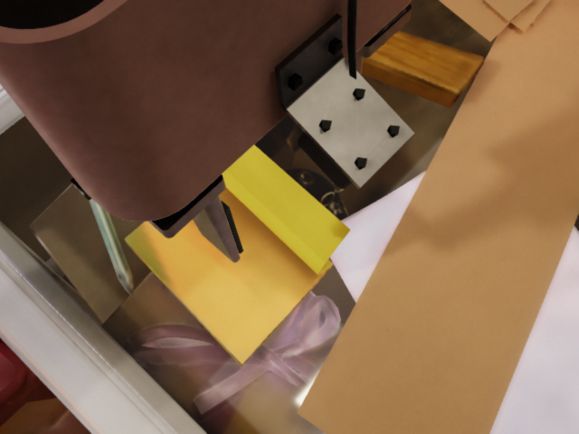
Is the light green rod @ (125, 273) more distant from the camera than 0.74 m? no
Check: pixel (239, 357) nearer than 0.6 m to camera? yes
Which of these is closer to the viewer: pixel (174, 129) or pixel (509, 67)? pixel (174, 129)
